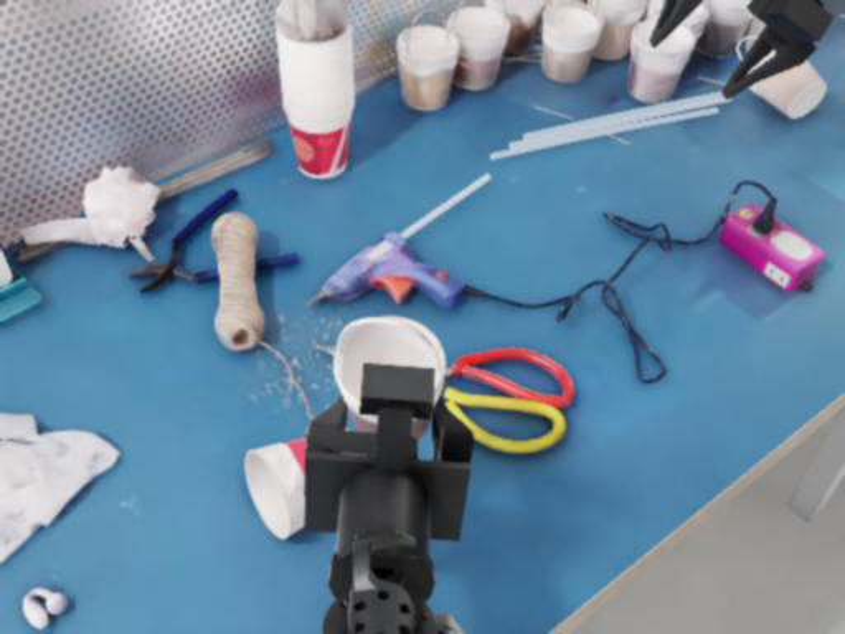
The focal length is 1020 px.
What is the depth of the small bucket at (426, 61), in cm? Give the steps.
Real span ≈ 6.8 cm
Edge pixels: (398, 59), (457, 59)
Span in the image = 457 - 398 = 59 px
Depth = focal length * real span / span in the image = 1020 * 6.8 / 59 = 117.6 cm
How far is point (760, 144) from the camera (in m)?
1.20
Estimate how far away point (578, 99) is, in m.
1.24
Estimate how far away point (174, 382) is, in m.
0.91
